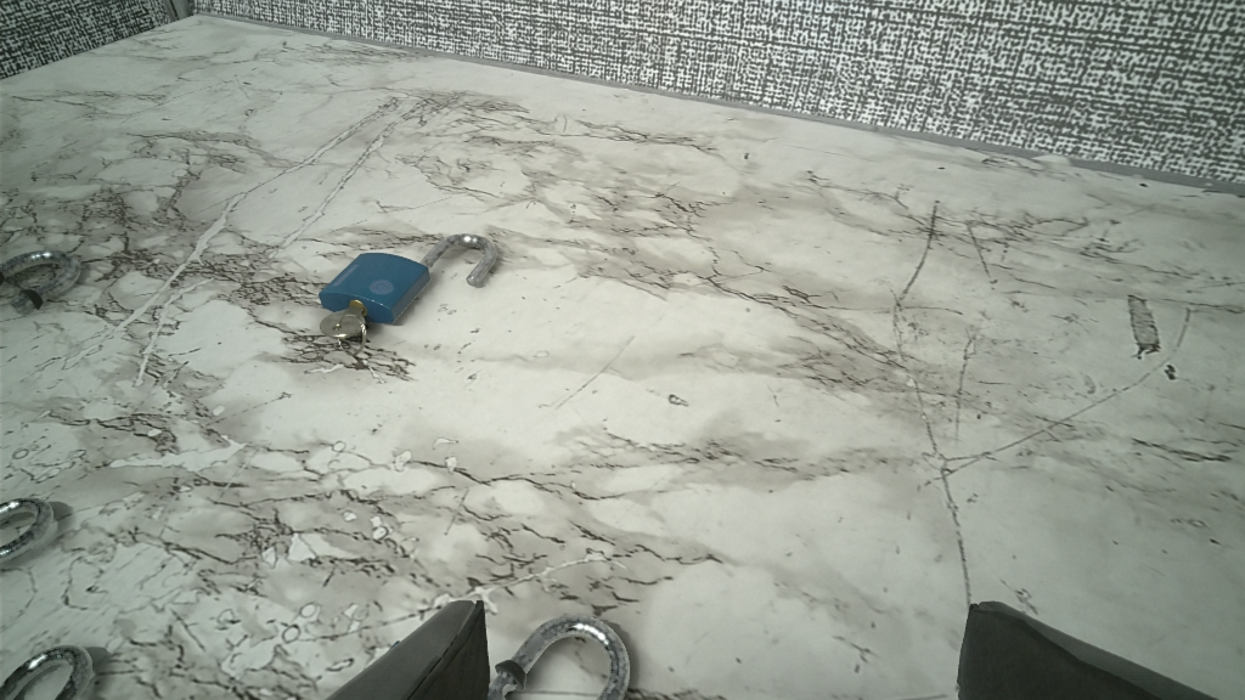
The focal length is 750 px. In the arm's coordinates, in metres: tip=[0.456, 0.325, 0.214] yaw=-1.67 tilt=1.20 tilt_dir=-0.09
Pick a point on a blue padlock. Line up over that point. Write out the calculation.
Blue padlock: at (375, 278)
Spot straight below the gripper: below the image
Gap right in the image: about -0.130 m
Gap up in the image: about 0.236 m
Image right, in the arm's axes = (cos(yaw), sin(yaw)) = (cos(-1.67), sin(-1.67)) = (-0.099, -0.995)
Image up, in the arm's axes = (-sin(yaw), cos(yaw)) = (0.995, -0.099)
Move = gap right * image right + gap up * image up = -0.130 * (-0.099, -0.995) + 0.236 * (0.995, -0.099) = (0.248, 0.106) m
Target = tip + move = (0.456, 0.325) + (0.248, 0.106) = (0.704, 0.431) m
Distance to move = sqrt(0.248^2 + 0.106^2) = 0.270 m
Lined up already (within 0.02 m)? 0.270 >= 0.02, so no
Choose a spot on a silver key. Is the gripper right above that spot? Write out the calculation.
Silver key: at (354, 325)
Spot straight below the gripper: below the image
Gap right in the image: about -0.134 m
Gap up in the image: about 0.211 m
Image right, in the arm's axes = (cos(yaw), sin(yaw)) = (cos(-1.67), sin(-1.67)) = (-0.099, -0.995)
Image up, in the arm's axes = (-sin(yaw), cos(yaw)) = (0.995, -0.099)
Move = gap right * image right + gap up * image up = -0.134 * (-0.099, -0.995) + 0.211 * (0.995, -0.099) = (0.223, 0.112) m
Target = tip + move = (0.456, 0.325) + (0.223, 0.112) = (0.679, 0.437) m
Distance to move = sqrt(0.223^2 + 0.112^2) = 0.250 m
Lined up (within 0.02 m)? 0.250 >= 0.02, so no
